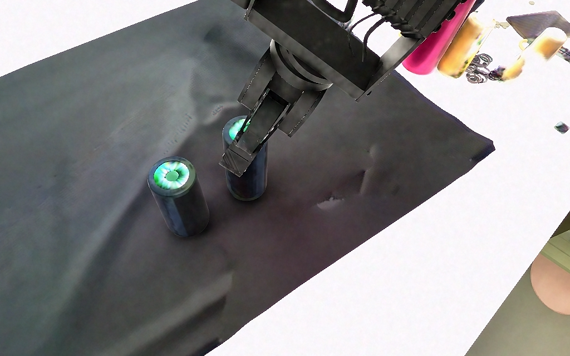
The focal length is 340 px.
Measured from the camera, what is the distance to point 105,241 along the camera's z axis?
425mm

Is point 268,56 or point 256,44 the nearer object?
point 268,56

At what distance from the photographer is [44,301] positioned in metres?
0.39

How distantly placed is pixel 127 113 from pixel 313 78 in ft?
1.28

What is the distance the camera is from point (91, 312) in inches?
15.14

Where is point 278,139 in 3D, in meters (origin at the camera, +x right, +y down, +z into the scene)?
(-0.011, -0.060, 0.529)

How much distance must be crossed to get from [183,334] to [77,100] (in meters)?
0.39

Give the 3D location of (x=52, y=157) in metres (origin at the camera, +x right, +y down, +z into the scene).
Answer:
(-0.323, -0.029, 0.471)

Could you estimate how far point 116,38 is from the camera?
0.60 meters

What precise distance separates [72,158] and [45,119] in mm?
86

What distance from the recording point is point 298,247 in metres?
0.45

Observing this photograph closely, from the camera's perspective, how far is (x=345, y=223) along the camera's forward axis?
18.42 inches

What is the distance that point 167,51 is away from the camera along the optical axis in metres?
0.59

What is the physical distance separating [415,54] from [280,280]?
46.2cm

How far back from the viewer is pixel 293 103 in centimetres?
26.6

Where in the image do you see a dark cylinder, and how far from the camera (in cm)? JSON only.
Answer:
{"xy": [181, 208], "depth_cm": 36.7}

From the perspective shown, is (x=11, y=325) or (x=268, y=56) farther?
(x=11, y=325)

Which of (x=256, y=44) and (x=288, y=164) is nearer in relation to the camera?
(x=288, y=164)
